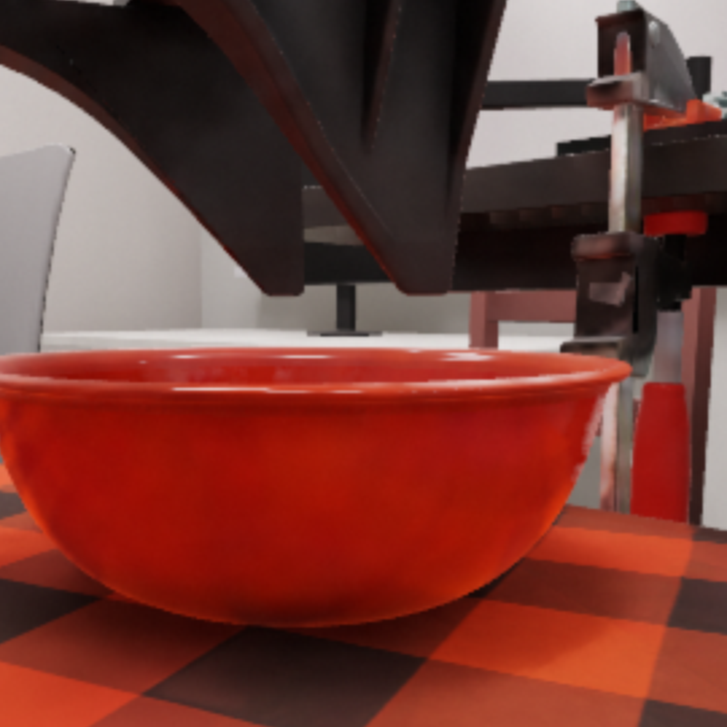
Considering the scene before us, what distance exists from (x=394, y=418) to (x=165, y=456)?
4.2cm

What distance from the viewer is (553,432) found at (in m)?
0.18

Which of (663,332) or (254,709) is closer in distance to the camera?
(254,709)

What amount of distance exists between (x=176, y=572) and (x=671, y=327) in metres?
0.27

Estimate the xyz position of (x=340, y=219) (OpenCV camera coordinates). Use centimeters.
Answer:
(-1.2, -6.7, 42.3)

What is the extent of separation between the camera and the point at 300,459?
6.14 inches

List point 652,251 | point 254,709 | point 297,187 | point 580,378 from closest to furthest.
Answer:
point 254,709, point 580,378, point 297,187, point 652,251

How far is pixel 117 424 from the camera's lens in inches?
6.24

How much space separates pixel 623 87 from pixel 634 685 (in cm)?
21.2

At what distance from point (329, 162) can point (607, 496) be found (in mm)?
193

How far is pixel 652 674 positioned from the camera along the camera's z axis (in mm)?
173

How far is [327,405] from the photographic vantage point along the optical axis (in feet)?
0.50

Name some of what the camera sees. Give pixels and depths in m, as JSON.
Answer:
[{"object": "red bowl", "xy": [345, 523], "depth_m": 0.162}]

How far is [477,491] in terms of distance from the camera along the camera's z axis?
0.559ft

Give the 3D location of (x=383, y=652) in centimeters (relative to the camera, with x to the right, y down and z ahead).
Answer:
(0.4, 5.9, 17.9)

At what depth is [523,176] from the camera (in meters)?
0.37

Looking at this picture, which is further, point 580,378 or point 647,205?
point 647,205

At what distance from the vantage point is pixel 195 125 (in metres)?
0.25
